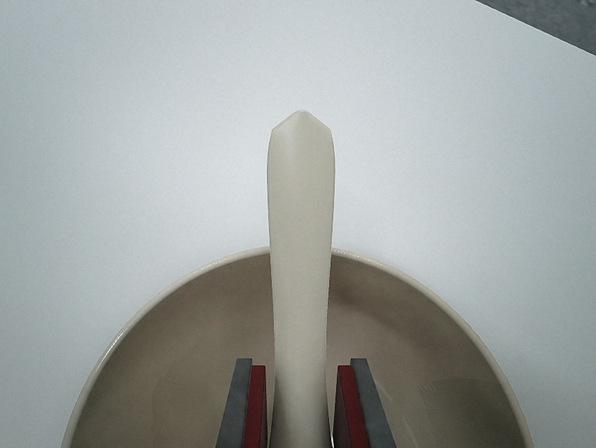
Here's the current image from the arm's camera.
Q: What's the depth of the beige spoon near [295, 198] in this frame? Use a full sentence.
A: The beige spoon near [295, 198] lies at roughly 8.2 cm from the camera.
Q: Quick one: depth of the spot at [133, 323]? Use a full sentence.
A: The camera is separated from the spot at [133, 323] by 12.7 cm.
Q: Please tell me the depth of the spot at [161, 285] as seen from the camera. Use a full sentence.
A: The camera sees the spot at [161, 285] at a depth of 19.4 cm.
